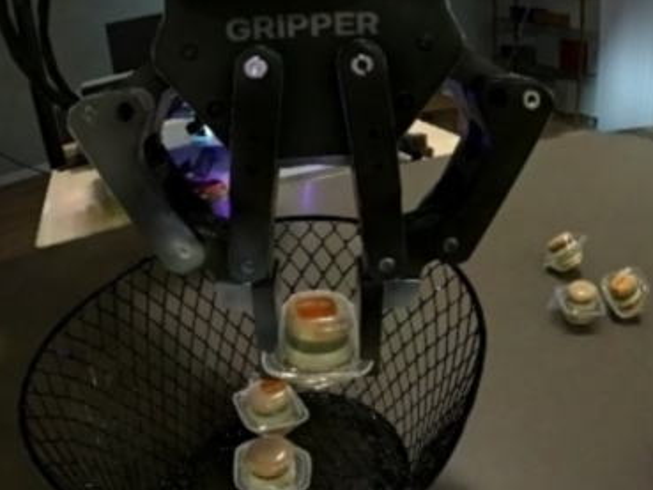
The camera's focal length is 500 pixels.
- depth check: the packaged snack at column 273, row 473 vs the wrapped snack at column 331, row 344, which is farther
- the packaged snack
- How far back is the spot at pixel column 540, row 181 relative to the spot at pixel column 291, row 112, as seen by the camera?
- 482 millimetres
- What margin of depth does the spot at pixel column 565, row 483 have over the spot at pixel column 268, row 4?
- 113 millimetres
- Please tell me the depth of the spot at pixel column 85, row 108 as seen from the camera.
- 123 millimetres
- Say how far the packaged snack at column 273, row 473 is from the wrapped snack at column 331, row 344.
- 101 millimetres
